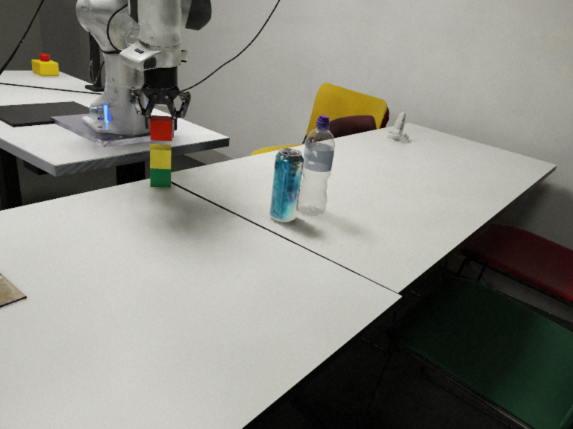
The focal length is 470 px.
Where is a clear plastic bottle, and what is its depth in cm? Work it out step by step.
Position in the image: (314, 192)
Opposite edges: (309, 215), (322, 129)
Size in the image = √((322 − 309)² + (215 − 129)²) = 87 px
Actual size ≈ 21.4 cm
Distance = focal length × actual size / size in the image = 470 × 21.4 / 87 = 115.6 cm
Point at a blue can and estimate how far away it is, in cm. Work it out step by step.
Position in the image: (290, 182)
Opposite edges: (282, 221), (290, 148)
Size in the image = √((290 − 282)² + (221 − 148)²) = 73 px
Actual size ≈ 17.3 cm
Distance = focal length × actual size / size in the image = 470 × 17.3 / 73 = 111.4 cm
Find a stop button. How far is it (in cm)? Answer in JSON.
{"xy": [48, 69], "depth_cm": 207.9}
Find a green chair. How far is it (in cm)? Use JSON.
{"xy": [466, 345], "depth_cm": 124.5}
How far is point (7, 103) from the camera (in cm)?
160.7
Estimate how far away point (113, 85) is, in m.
1.38
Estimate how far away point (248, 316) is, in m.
0.77
